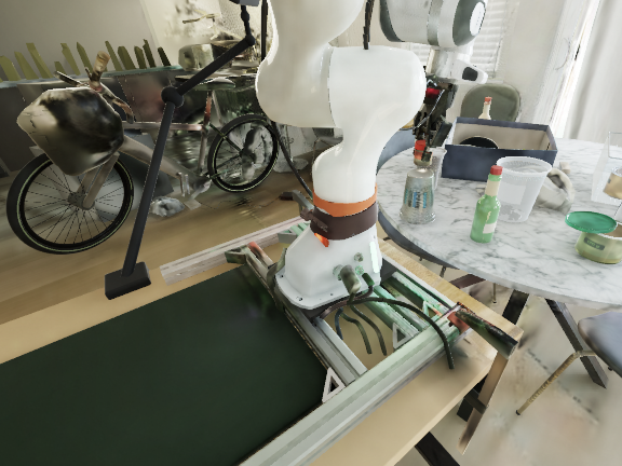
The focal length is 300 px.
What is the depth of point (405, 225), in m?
0.770
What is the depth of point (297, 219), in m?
0.806
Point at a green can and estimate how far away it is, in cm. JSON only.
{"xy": [621, 240], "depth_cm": 57.3}
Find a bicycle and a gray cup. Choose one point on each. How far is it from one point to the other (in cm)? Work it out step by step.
Bicycle: at (93, 127), depth ≈ 148.0 cm
Gray cup: at (411, 209), depth ≈ 76.1 cm
Difference in the image plane ≈ 149.7 cm
Depth difference = 148.0 - 76.1 = 71.9 cm
Straight-line distance = √(difference in the image plane² + depth difference²) = √(149.7² + 71.9²) = 166.1 cm
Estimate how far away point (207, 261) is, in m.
0.677
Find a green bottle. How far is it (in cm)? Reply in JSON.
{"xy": [486, 217], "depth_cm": 65.0}
